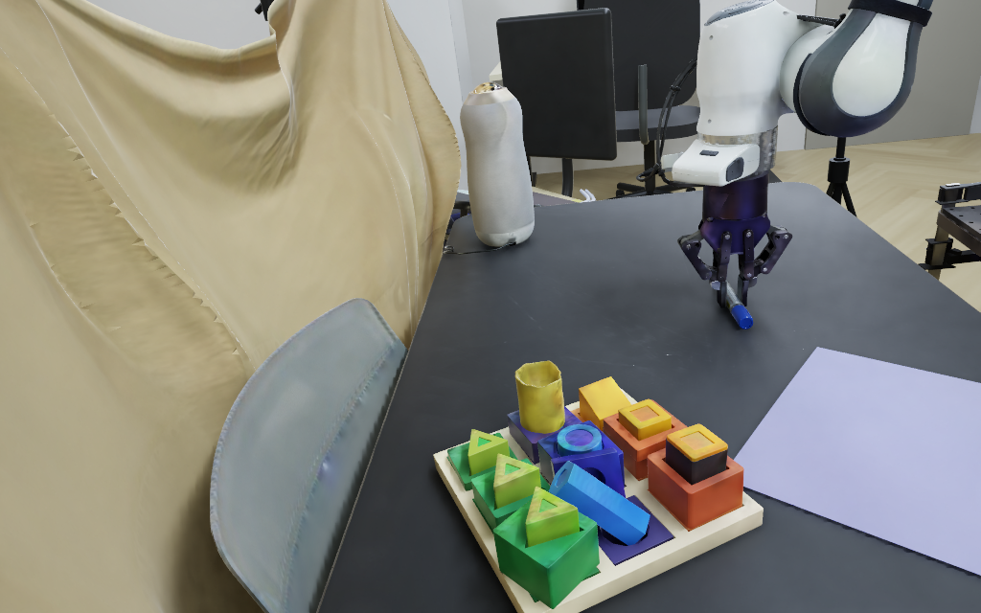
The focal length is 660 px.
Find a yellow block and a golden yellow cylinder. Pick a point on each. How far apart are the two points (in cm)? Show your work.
Yellow block: pixel (654, 420), depth ≈ 57.3 cm
Golden yellow cylinder: pixel (530, 381), depth ≈ 62.8 cm
Offset across the image ≈ 10.8 cm
Depth offset = 62.8 - 57.3 = 5.5 cm
Distance = √(offset across the image² + depth offset²) = √(10.8² + 5.5²) = 12.1 cm
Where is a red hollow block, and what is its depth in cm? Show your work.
Pixel: (695, 504)
Edge pixels: (648, 485), (742, 496)
Size in pixels = √((742 - 648)² + (496 - 485)²) = 95 px
True size ≈ 7.3 cm
Distance from the camera = focal length × true size / size in pixels = 660 × 7.3 / 95 = 50.7 cm
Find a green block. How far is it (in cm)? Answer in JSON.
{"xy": [546, 575], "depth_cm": 45.5}
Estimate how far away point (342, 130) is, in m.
1.10
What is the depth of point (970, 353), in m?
0.71
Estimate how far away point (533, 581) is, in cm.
47.3
